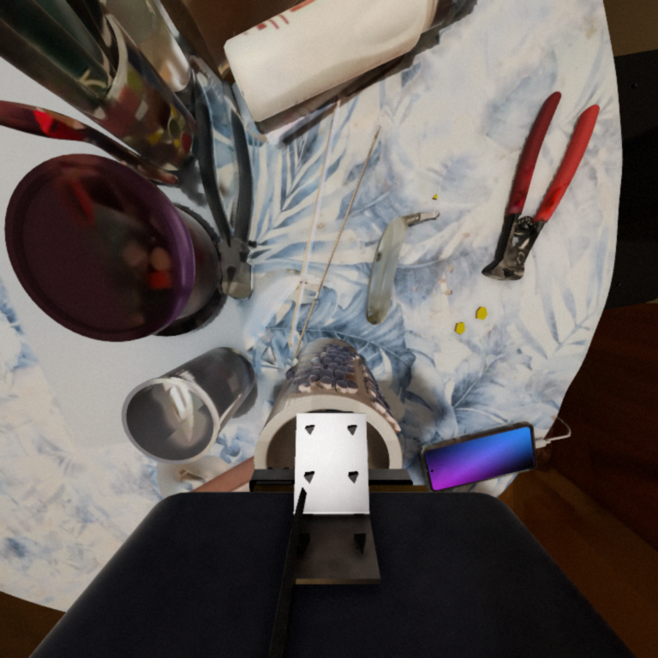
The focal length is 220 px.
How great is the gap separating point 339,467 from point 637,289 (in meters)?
0.973

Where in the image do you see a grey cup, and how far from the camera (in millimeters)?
(200,411), 258 millimeters

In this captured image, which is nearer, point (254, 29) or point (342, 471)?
point (342, 471)

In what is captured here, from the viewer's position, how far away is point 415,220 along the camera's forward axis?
239 millimetres

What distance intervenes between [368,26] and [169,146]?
203 mm

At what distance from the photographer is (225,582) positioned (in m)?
0.062

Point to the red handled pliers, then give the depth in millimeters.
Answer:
(515, 267), 247 millimeters

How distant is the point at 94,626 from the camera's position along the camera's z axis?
0.177 ft

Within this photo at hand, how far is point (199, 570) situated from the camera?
0.213ft

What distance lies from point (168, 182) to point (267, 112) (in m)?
0.128

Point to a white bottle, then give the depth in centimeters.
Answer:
[346, 38], 18.1 centimeters

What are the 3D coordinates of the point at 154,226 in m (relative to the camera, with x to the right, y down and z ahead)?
(-0.144, -0.084, 0.178)

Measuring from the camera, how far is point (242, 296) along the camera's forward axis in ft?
0.831

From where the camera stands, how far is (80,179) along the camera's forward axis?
0.171 meters

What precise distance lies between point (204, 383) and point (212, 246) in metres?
0.150

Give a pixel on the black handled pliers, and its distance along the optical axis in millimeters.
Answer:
(236, 269), 247 millimeters

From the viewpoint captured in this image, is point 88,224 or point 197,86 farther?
point 197,86

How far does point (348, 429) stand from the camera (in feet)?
0.267

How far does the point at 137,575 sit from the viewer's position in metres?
0.064

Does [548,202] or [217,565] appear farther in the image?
[548,202]

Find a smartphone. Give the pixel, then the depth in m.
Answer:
[488, 460], 0.304 m

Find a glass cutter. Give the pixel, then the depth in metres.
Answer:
(390, 239), 0.231 metres

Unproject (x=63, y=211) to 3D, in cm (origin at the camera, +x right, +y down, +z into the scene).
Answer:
(-21.5, -9.6, 17.6)
